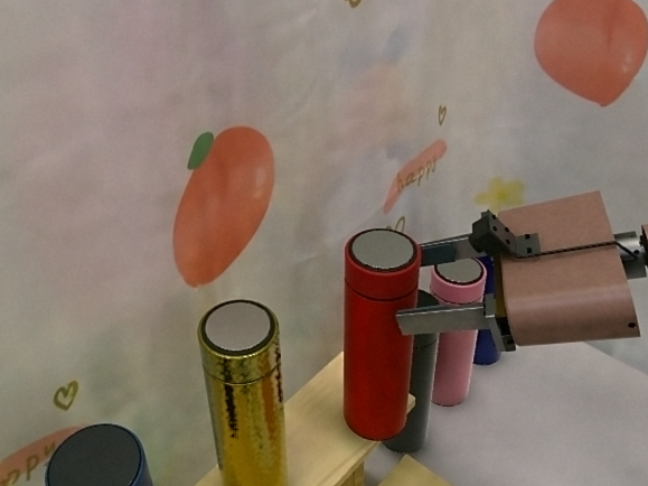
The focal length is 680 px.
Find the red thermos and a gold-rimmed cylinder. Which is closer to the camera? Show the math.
Red thermos: at (365, 364), depth: about 62.0 cm
Gold-rimmed cylinder: at (233, 355), depth: about 50.3 cm
Compare the depths: 50.3 < 62.0
Closer to the camera: gold-rimmed cylinder
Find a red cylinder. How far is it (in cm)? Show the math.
Position in the image: (383, 270)
Endpoints: (344, 264), (419, 264)
Apparent size = 419 - 344 = 75 px
True size: about 6.2 cm
Distance = focal length * true size / apparent size = 680 * 6.2 / 75 = 56.2 cm
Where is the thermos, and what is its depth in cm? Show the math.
Position in the image: (256, 440)
Endpoints: (214, 442), (285, 434)
Apparent size = sqrt((285 - 214)^2 + (442 - 434)^2) = 71 px
True size: about 6.1 cm
Distance = focal length * true size / apparent size = 680 * 6.1 / 71 = 58.4 cm
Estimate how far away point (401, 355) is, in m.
0.612
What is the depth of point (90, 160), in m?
0.480
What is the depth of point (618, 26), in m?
0.789
